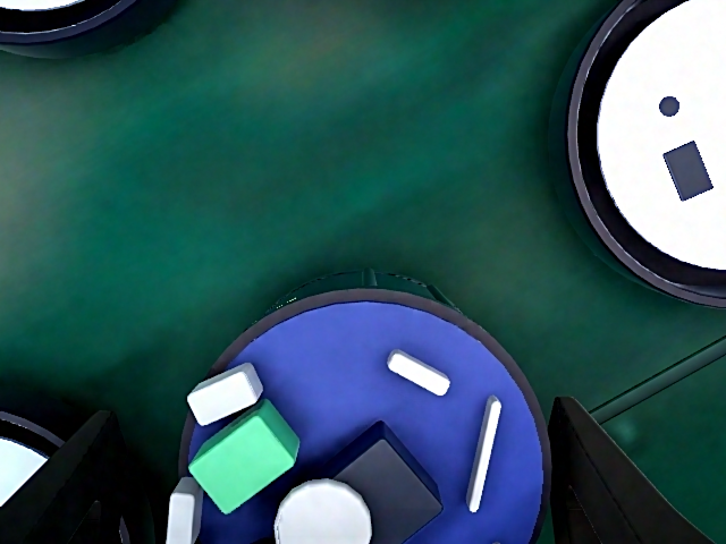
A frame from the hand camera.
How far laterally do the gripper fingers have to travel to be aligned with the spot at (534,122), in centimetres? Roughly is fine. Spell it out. right four centimetres
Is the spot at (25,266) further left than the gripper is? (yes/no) yes
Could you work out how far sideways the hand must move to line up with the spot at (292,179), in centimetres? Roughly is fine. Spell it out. left one centimetre
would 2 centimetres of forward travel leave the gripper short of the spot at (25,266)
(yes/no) yes
